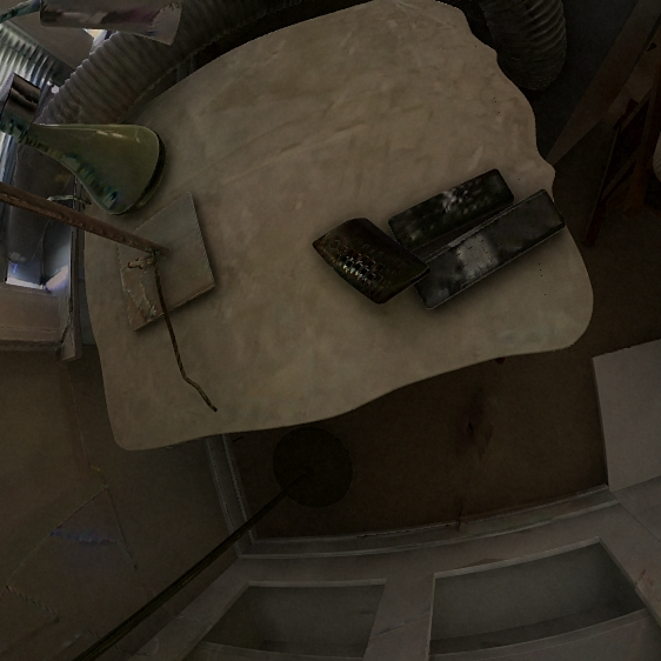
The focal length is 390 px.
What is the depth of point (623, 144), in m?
0.88
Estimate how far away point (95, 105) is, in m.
0.41
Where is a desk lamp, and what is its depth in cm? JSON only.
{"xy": [121, 167], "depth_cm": 40.3}
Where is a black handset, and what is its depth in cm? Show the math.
Location: (365, 242)
Edge pixels: (350, 285), (387, 235)
Apparent span = √((387 − 350)² + (285 − 235)²) = 62 px
Physical span ≈ 6.3 cm
Depth = focal length × physical span ÷ apparent span = 390 × 6.3 ÷ 62 = 39.6 cm
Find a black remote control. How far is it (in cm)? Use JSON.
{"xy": [414, 234], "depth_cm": 39.6}
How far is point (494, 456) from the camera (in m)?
0.96
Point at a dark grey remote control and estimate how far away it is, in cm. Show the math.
Location: (460, 264)
Edge pixels: (473, 228), (498, 268)
Apparent span = √((498 − 473)² + (268 − 228)²) = 47 px
Physical span ≈ 4.8 cm
Depth = focal length × physical span ÷ apparent span = 390 × 4.8 ÷ 47 = 39.8 cm
